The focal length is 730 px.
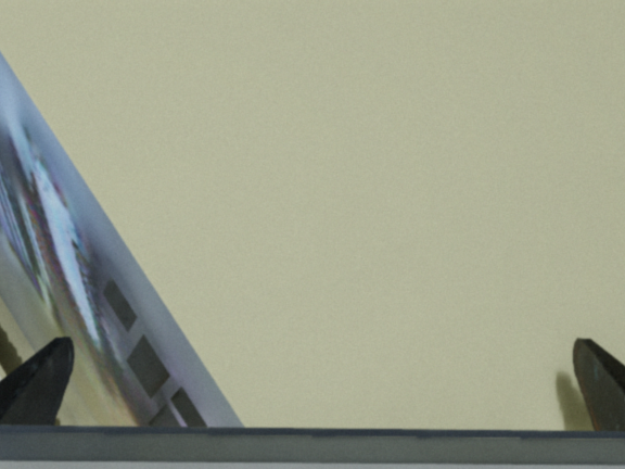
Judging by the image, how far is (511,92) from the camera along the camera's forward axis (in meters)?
0.221

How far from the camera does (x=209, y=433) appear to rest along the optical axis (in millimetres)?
28

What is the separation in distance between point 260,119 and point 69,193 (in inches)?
1.98

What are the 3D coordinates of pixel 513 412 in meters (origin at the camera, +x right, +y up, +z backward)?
(0.049, -0.044, -0.179)

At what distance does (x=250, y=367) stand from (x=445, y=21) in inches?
4.91

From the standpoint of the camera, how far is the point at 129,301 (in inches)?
6.97

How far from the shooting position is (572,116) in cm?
22.5

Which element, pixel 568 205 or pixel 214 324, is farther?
pixel 568 205

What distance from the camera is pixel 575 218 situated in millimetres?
210

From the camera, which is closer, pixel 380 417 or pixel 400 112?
pixel 380 417

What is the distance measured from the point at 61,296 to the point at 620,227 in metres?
0.166

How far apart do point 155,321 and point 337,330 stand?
1.66 inches

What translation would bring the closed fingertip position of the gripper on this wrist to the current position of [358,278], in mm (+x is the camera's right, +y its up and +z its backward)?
(9, 6, -21)

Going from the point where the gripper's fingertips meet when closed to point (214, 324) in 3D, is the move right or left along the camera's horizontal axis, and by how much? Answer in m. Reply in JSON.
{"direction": "left", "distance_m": 0.024}

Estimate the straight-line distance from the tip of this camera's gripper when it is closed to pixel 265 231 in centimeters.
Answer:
2.8

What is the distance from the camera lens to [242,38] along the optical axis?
19.6 centimetres

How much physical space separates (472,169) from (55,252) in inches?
4.65

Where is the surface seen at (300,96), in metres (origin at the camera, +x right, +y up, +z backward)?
(-0.003, 0.037, -0.195)

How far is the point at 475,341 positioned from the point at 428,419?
2.5 cm

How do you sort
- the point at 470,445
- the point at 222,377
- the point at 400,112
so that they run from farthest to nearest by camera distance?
the point at 400,112
the point at 222,377
the point at 470,445

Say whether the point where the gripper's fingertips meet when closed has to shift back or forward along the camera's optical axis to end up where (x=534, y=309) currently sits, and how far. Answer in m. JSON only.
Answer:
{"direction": "forward", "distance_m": 0.034}

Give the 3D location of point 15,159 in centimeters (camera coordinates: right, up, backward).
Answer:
(-7.9, 2.0, -19.6)

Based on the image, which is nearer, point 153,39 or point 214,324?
point 214,324

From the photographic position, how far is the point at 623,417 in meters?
0.123

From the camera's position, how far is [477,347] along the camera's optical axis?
0.183 meters

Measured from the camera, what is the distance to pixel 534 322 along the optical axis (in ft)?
0.628

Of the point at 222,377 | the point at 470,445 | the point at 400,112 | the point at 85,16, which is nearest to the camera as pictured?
the point at 470,445
